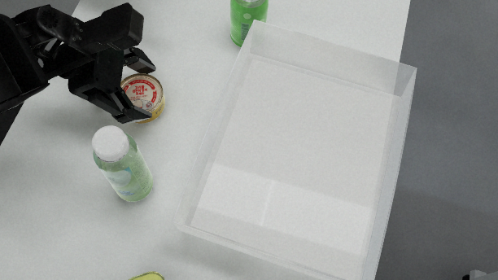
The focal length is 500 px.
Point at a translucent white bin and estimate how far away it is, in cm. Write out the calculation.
Location: (291, 183)
Opposite edges: (269, 261), (336, 44)
Size in the image = sqrt((336 - 269)^2 + (261 - 44)^2) = 227 px
Physical size ≈ 34.3 cm
Depth = focal length * physical size / size in the image = 500 * 34.3 / 227 = 75.6 cm
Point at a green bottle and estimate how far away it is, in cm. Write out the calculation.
Location: (129, 185)
Opposite edges: (107, 179), (144, 159)
Size in the image = sqrt((144 - 107)^2 + (179 - 159)^2) = 42 px
Physical size ≈ 5.3 cm
Depth = focal length * physical size / size in the image = 500 * 5.3 / 42 = 63.1 cm
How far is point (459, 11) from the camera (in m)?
1.886
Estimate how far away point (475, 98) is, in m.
1.726
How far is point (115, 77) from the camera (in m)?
0.689
